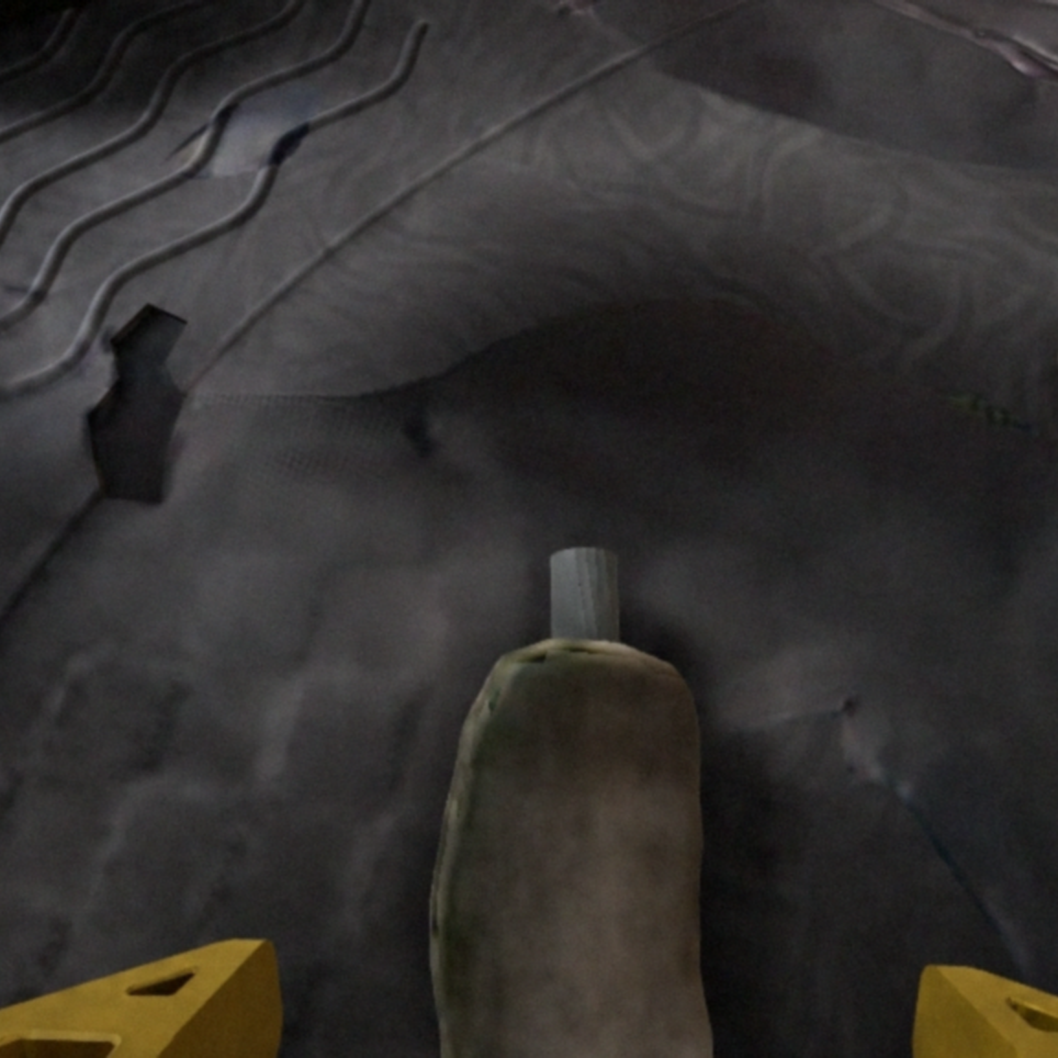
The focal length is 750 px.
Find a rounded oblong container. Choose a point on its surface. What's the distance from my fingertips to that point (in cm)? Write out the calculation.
Where the fingertips would meet: at (590, 980), depth ≈ 8.5 cm
Rounded oblong container: at (568, 772), depth ≈ 10.1 cm
Ahead = object depth - fingertip depth = 10.1 - 8.5 = 1.6 cm
Right of the fingertips ≈ -0.2 cm
Down from the fingertips ≈ -1.8 cm
Total distance = sqrt(ahead^2 + right^2 + down^2) = sqrt(1.6^2 + (-0.2)^2 + (-1.8)^2) = 2.4 cm
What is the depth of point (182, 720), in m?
0.12
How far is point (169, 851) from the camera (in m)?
0.12
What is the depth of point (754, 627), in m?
0.13
